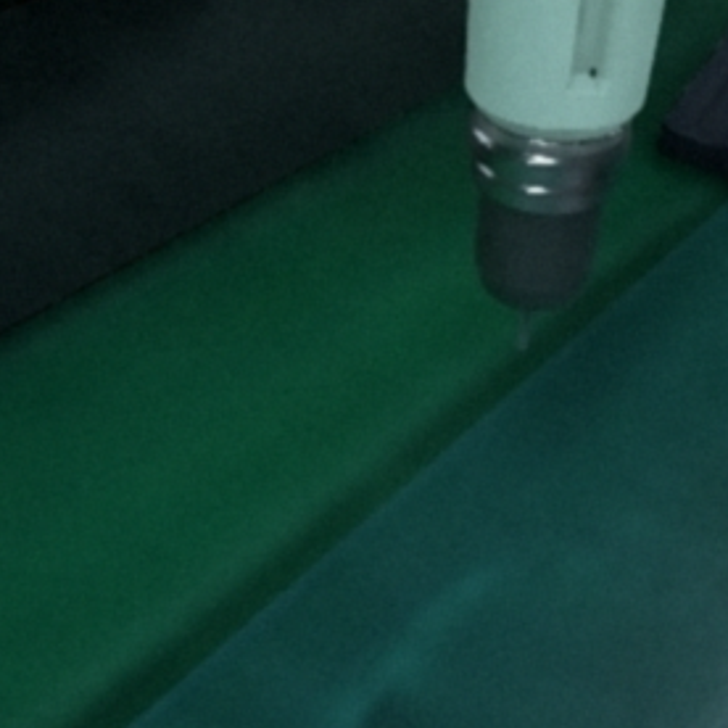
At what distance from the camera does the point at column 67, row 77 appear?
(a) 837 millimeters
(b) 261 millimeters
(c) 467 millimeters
c
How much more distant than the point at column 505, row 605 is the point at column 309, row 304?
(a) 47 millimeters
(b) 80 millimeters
b
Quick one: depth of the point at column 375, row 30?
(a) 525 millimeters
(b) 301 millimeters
a
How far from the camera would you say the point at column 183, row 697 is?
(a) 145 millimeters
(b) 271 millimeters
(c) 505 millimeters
b
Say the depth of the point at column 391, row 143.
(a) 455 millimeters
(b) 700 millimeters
a
